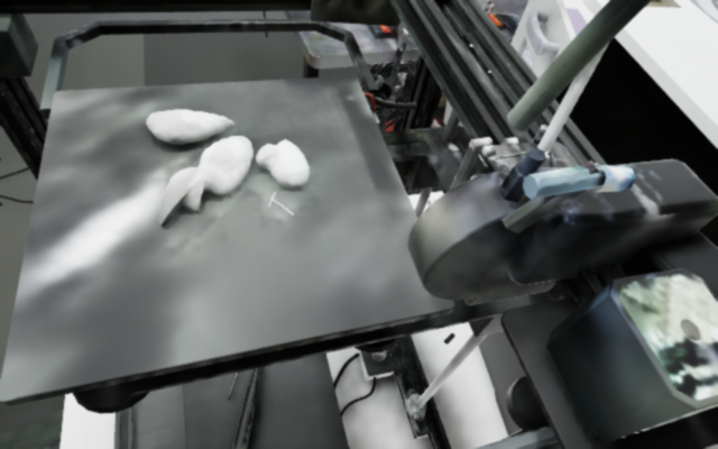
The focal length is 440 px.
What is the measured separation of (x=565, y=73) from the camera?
136mm

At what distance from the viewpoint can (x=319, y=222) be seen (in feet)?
0.944

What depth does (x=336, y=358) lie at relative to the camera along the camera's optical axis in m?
0.678

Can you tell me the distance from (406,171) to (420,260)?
27.3 cm

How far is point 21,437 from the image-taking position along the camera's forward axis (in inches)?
51.54

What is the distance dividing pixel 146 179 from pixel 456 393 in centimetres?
55.5

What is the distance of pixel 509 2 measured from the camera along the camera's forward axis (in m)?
1.030

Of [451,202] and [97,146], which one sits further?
[97,146]

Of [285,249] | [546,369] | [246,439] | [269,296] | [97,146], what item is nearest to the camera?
[546,369]

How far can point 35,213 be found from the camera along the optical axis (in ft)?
0.867

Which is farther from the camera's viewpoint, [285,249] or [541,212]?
[285,249]

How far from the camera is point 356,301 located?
0.843ft

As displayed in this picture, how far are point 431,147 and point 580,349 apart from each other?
281 millimetres

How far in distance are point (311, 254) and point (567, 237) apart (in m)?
0.153

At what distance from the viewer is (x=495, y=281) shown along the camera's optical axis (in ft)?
0.667

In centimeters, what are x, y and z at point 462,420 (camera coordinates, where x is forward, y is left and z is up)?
(64.8, -15.2, -28.7)

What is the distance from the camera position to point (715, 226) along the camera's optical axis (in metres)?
0.325

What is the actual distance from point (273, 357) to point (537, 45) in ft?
1.592

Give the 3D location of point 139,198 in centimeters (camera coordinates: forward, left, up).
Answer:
(28.1, 13.9, 1.7)

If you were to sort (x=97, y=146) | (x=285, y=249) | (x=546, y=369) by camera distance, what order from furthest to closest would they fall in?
(x=97, y=146)
(x=285, y=249)
(x=546, y=369)

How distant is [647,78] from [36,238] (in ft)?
1.514

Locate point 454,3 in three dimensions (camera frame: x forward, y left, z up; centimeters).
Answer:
(40.1, -8.7, 20.0)

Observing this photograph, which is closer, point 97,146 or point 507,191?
point 507,191
